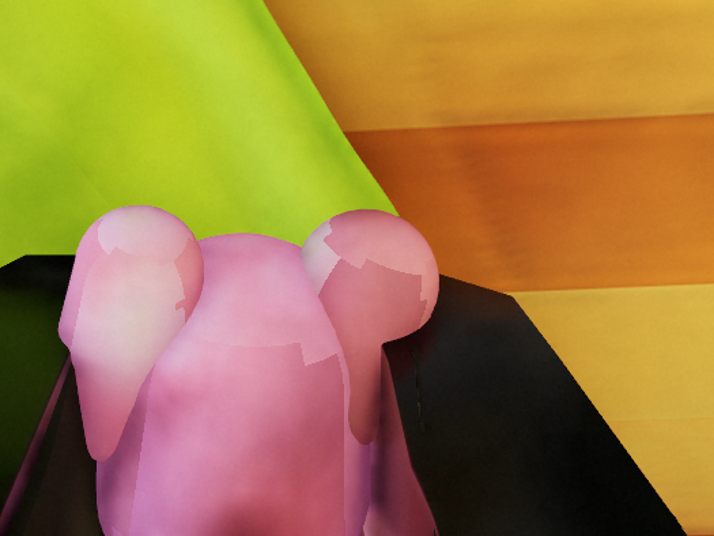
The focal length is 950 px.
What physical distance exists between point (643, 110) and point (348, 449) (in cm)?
8.6

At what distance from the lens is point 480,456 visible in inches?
2.48

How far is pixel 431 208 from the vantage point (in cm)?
14.8

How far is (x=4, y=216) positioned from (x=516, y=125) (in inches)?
2.97

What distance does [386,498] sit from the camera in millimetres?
75

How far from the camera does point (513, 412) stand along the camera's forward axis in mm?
67

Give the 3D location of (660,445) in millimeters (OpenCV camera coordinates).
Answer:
(55, 32, 176)

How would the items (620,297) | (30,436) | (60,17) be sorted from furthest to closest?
(620,297), (60,17), (30,436)

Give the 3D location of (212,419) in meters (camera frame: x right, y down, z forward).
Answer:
(-0.011, 0.011, 0.069)

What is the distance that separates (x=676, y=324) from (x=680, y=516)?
46mm

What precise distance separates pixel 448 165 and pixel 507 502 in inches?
3.56

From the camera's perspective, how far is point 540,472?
6.2 cm

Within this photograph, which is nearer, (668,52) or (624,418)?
(668,52)

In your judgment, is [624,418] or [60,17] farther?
[624,418]

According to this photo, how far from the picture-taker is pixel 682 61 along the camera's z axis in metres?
0.137

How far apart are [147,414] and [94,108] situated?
69 mm

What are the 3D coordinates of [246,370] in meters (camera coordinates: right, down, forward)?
(-0.008, 0.007, 0.069)

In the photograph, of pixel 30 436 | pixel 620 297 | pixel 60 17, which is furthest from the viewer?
pixel 620 297

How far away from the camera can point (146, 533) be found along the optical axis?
7.4 cm

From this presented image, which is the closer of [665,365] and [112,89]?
[112,89]

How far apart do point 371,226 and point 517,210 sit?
7.9 centimetres

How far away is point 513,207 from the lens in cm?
14.9

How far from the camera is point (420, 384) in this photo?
6.8cm
